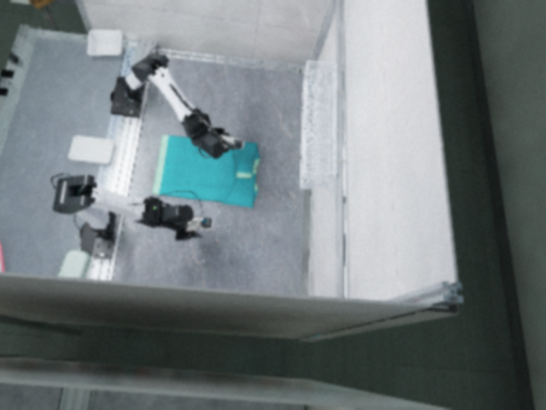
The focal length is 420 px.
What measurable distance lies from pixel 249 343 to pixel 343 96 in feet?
4.61

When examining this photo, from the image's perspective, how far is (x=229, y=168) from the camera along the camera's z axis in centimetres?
169.4

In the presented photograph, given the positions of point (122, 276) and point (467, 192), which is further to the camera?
point (467, 192)

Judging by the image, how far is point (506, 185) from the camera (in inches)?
101.92

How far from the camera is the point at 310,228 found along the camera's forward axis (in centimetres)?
168.0

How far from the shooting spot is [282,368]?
2180 millimetres

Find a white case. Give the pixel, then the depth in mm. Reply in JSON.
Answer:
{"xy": [84, 154], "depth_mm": 1604}

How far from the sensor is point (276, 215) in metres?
1.66

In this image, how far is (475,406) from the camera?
225.4cm

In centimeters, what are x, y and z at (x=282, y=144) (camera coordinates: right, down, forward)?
(3.8, -25.7, 177.3)

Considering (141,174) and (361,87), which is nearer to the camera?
(361,87)

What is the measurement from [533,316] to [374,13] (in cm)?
191.0

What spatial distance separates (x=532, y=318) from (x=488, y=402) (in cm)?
50.2

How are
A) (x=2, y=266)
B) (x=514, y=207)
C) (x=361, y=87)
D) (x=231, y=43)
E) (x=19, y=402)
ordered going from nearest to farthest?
(x=361, y=87), (x=19, y=402), (x=2, y=266), (x=231, y=43), (x=514, y=207)

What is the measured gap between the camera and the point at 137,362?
6.850 feet

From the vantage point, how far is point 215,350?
216.1 cm

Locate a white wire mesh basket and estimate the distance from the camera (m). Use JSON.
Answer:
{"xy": [334, 120], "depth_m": 1.371}

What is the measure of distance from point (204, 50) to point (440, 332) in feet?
6.38

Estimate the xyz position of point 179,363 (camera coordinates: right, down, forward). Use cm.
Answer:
(-48.0, 81.5, 211.5)
